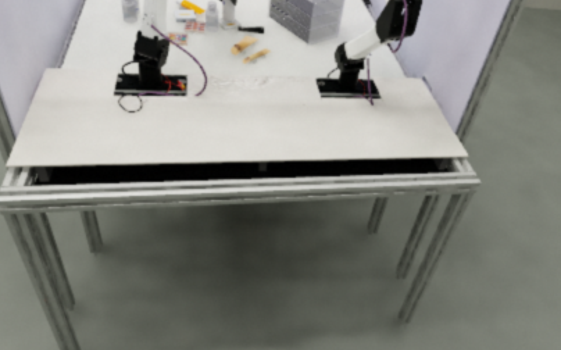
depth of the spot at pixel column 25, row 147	124 centimeters
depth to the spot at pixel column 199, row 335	175 centimeters
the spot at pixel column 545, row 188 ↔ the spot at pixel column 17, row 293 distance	244 centimeters
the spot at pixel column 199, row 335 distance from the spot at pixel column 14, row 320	60 centimeters
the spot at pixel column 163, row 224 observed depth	210 centimeters
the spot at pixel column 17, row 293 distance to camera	183 centimeters
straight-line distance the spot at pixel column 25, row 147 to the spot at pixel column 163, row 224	91 centimeters
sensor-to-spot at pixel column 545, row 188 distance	246 centimeters
